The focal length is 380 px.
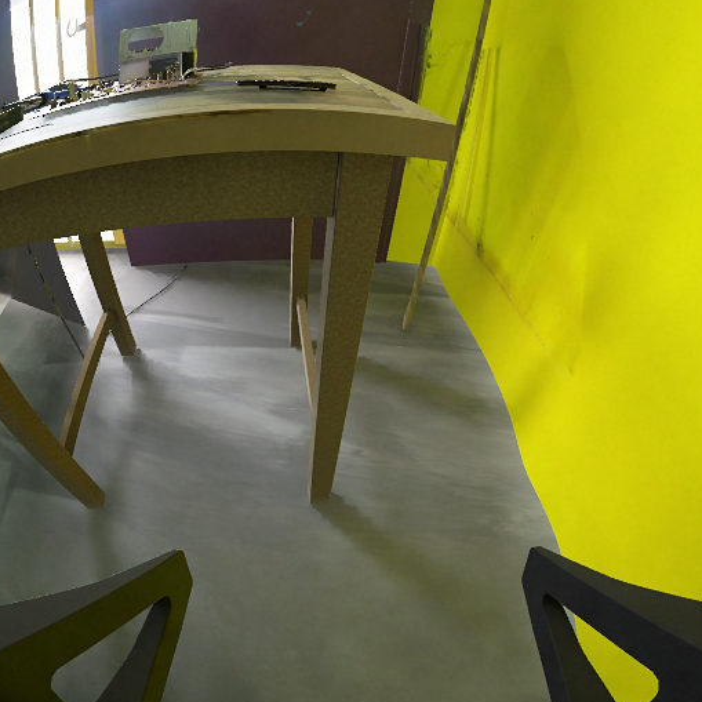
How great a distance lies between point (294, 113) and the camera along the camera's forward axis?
22.8 cm

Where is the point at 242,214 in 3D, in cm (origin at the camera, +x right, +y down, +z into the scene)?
(-9.8, -12.4, 32.1)

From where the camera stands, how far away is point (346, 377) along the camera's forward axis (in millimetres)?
499

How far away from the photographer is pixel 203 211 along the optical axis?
0.310 m

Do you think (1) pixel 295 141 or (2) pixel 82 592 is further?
(1) pixel 295 141

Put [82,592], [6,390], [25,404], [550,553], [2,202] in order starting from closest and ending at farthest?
[82,592], [550,553], [2,202], [6,390], [25,404]

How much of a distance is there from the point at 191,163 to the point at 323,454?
507 millimetres

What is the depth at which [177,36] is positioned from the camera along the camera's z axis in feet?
1.310

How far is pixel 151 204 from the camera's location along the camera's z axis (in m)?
0.291

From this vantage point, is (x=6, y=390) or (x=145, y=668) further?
(x=6, y=390)

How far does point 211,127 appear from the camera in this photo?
0.222m

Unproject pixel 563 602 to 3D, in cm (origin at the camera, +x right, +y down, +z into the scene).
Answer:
(5.1, 5.9, 6.7)

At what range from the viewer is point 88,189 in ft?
0.860

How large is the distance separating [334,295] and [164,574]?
13.41 inches

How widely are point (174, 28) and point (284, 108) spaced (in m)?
0.433

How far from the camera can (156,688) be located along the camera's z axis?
0.199 ft

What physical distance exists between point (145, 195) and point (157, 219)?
1.09 inches
